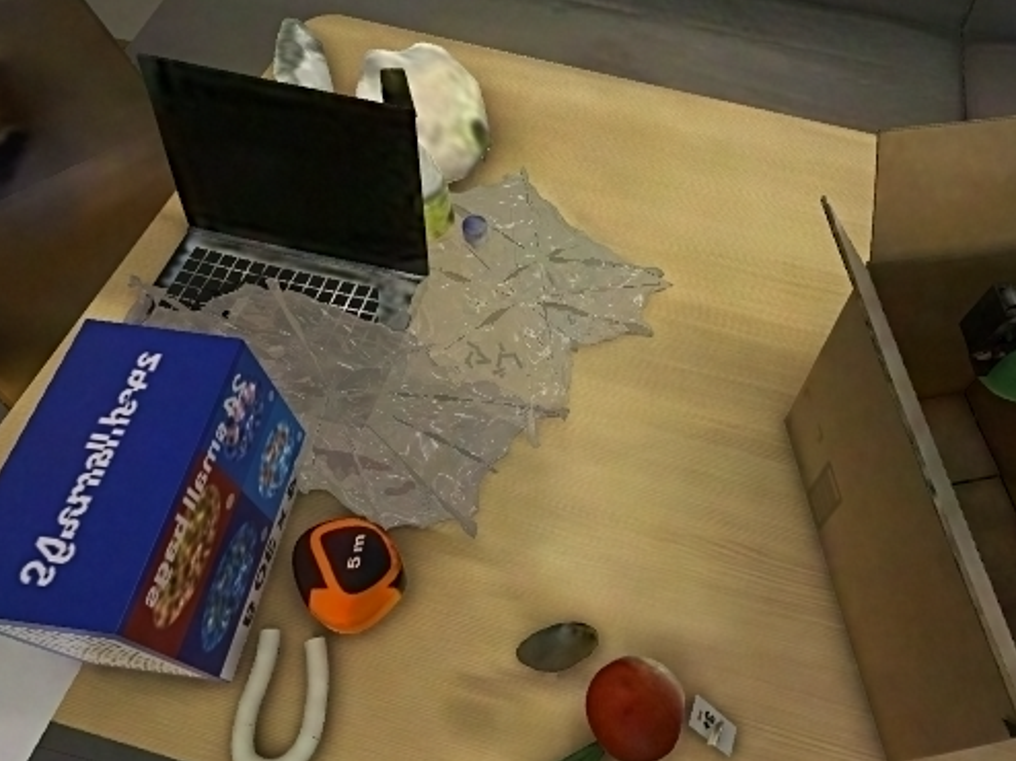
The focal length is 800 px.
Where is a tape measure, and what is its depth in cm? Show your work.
Location: (354, 558)
Opposite edges: (323, 522), (374, 623)
Span in the image = sqrt((374 - 323)**2 + (623 - 522)**2) = 113 px
Real span ~ 10.1 cm
Depth = focal length * real span / span in the image = 800 * 10.1 / 113 = 71.5 cm
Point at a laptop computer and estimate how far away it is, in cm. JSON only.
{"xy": [270, 159], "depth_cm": 81.2}
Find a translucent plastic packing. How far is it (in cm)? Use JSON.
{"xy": [360, 402], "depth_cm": 79.1}
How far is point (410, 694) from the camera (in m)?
0.684
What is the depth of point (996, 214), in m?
0.624
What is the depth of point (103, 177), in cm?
128.4
